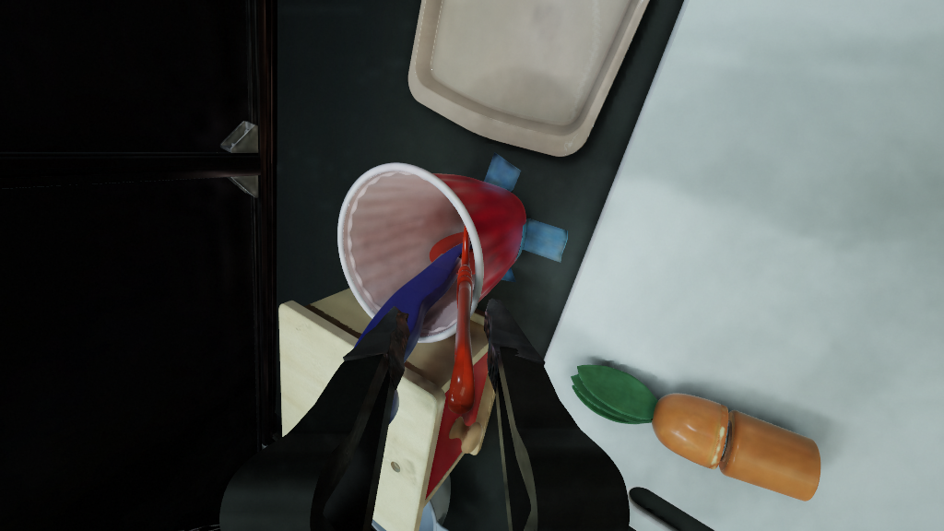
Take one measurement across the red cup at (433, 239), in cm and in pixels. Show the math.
Actual size: about 15.1 cm
Endpoints: (338, 249), (556, 227)
Size in pixels = sqrt((556 - 338)^2 + (249 - 227)^2) = 219 px
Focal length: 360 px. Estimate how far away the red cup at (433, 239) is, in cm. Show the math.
Depth = focal length * actual size / size in pixels = 360 * 15.1 / 219 = 24.8 cm
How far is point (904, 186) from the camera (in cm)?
16.9
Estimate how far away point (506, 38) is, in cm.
24.5
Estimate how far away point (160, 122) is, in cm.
32.4
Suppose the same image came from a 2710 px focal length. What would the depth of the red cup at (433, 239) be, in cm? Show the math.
Depth = focal length * actual size / size in pixels = 2710 * 15.1 / 219 = 186.9 cm
